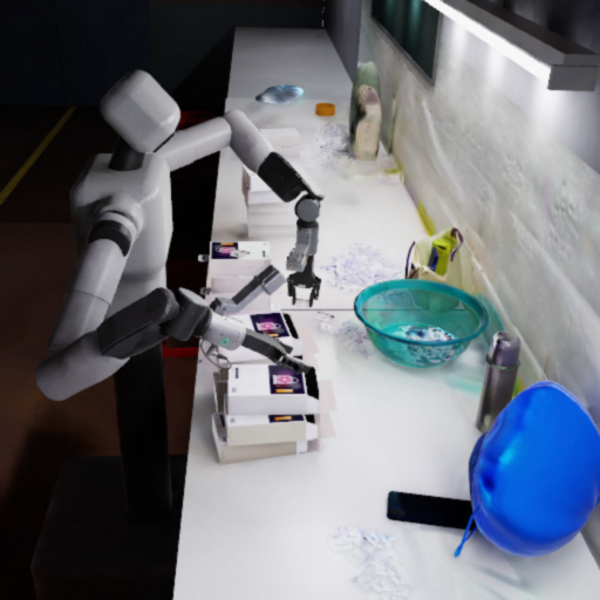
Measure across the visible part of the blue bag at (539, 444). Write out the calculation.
True size ≈ 30.3 cm
Edge pixels: (522, 556), (550, 381)
Size in pixels = sqrt((550 - 522)^2 + (556 - 381)^2) = 177 px
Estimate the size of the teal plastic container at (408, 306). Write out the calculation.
True size ≈ 31.5 cm
Edge pixels: (363, 323), (488, 323)
Size in pixels = 488 - 363 = 125 px
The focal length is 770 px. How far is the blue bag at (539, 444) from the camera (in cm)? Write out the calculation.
Depth = focal length * true size / size in pixels = 770 * 30.3 / 177 = 131.8 cm
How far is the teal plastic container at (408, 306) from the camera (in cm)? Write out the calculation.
Depth = focal length * true size / size in pixels = 770 * 31.5 / 125 = 194.0 cm
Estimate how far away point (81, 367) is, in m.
1.397
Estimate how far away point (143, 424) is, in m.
1.987
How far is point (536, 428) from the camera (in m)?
1.311
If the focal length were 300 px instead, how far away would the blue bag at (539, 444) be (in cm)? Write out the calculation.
Depth = focal length * true size / size in pixels = 300 * 30.3 / 177 = 51.4 cm
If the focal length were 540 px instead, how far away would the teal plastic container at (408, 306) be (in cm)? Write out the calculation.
Depth = focal length * true size / size in pixels = 540 * 31.5 / 125 = 136.1 cm
